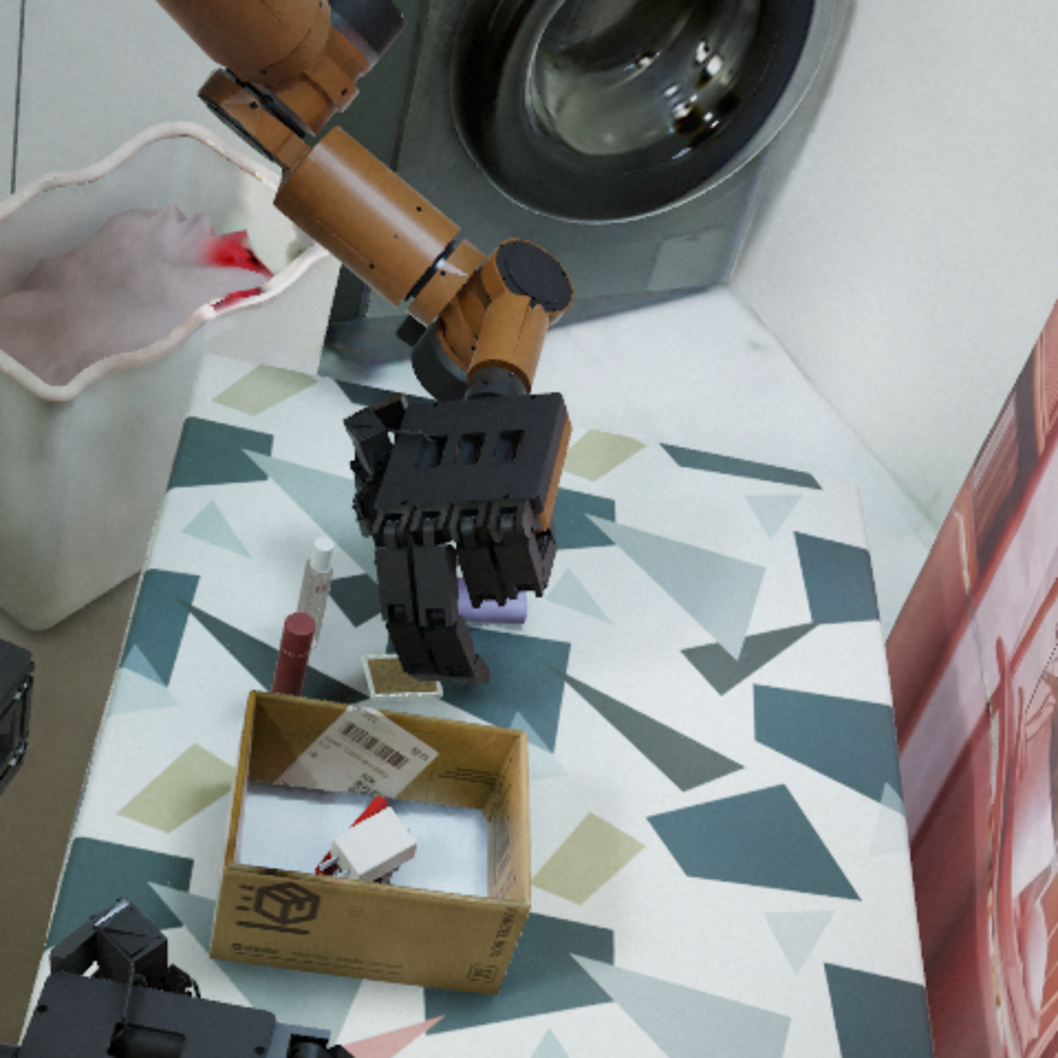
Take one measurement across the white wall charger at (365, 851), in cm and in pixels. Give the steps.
True size ~ 5.2 cm
Endpoints: (339, 867), (406, 828)
Size in the image = sqrt((406 - 339)**2 + (867 - 828)**2) = 78 px
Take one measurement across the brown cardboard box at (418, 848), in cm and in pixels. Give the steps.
True size ~ 20.3 cm
Endpoints: (227, 823), (530, 864)
Size in the image = sqrt((530 - 227)**2 + (864 - 823)**2) = 306 px
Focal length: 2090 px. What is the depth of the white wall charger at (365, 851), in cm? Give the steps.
Distance = focal length * true size / size in the image = 2090 * 5.2 / 78 = 139.3 cm
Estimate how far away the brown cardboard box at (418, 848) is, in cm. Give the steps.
Distance = focal length * true size / size in the image = 2090 * 20.3 / 306 = 138.7 cm
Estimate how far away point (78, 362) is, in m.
2.076
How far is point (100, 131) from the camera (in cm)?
235.2
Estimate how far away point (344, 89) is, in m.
1.697
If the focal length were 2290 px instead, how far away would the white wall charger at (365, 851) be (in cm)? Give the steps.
Distance = focal length * true size / size in the image = 2290 * 5.2 / 78 = 152.7 cm
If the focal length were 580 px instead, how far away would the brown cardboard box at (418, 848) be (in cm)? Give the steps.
Distance = focal length * true size / size in the image = 580 * 20.3 / 306 = 38.5 cm
